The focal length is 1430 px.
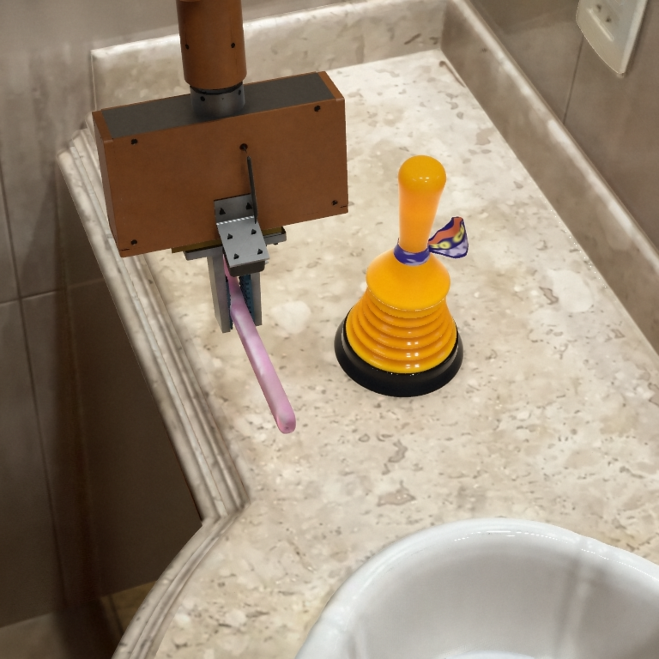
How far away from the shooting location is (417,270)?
3.328ft

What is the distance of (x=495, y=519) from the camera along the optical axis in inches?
38.32

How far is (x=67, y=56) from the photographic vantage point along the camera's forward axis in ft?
3.972

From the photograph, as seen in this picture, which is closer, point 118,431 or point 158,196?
point 158,196

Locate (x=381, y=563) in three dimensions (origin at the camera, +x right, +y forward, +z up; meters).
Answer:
(0.034, 0.942, -0.154)

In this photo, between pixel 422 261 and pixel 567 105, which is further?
pixel 567 105

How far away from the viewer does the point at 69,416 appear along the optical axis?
5.096ft

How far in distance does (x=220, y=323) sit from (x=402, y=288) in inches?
5.17

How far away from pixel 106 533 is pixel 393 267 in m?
0.840

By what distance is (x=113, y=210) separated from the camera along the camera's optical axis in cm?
91.6

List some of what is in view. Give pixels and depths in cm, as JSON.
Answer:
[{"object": "yellow-orange plunger", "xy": [384, 345], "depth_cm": 105.1}, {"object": "pink brush handle", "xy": [260, 360], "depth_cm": 95.7}]

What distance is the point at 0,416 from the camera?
1.511 m

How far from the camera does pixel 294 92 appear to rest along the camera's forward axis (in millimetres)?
929

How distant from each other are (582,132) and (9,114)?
0.487 m

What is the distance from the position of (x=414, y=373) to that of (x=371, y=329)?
0.046 meters

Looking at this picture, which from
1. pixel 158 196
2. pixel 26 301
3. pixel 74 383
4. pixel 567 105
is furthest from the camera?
pixel 74 383

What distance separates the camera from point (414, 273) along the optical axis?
1.014m

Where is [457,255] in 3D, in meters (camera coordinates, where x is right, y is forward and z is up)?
(0.092, 1.022, 0.053)
